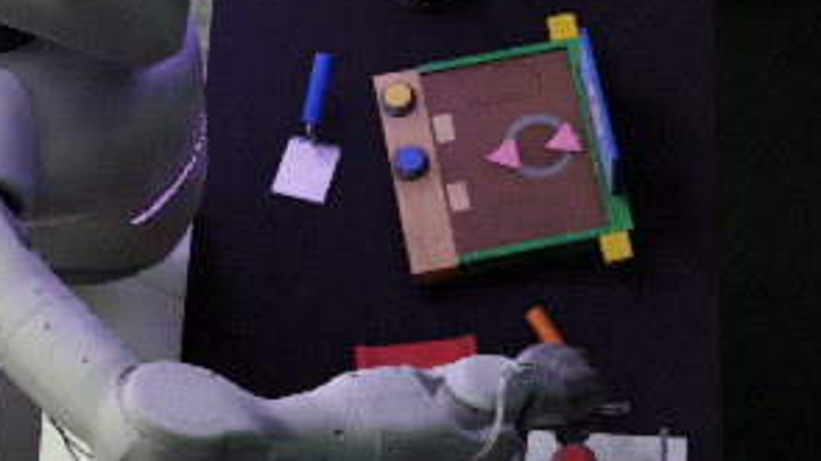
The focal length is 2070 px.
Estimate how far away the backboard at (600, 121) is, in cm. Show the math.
True size ≈ 17.5 cm
Edges: (580, 43), (617, 188)
Apparent size = √((617 - 580)² + (188 - 43)²) = 150 px
Depth = focal length · true size / apparent size = 2070 · 17.5 / 150 = 241.5 cm
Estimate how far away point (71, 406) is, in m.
1.773
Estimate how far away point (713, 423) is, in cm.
231.1
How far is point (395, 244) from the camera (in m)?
2.392
